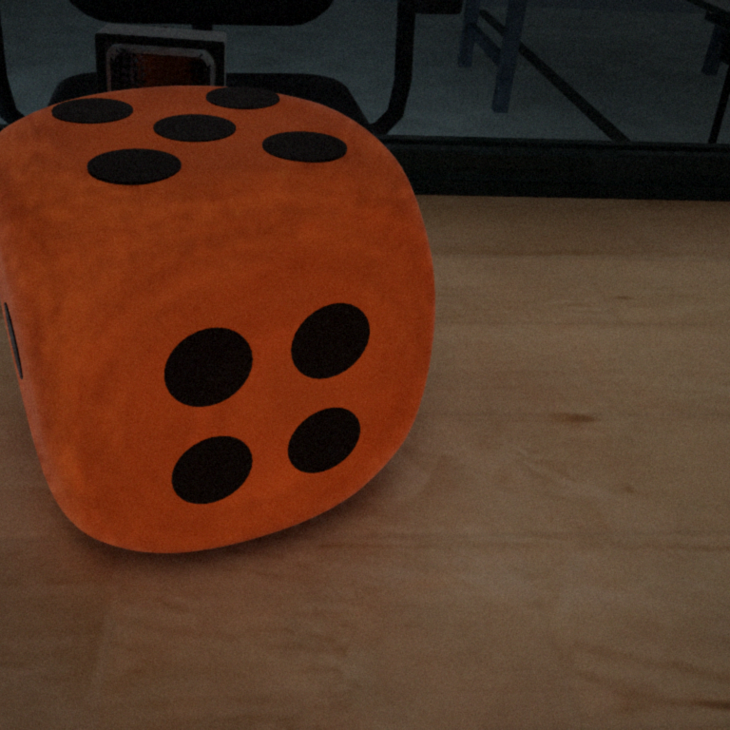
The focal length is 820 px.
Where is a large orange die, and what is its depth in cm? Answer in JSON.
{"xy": [271, 291], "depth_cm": 14.2}
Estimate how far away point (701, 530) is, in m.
0.190
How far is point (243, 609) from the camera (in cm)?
16.6
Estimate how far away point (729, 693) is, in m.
0.155
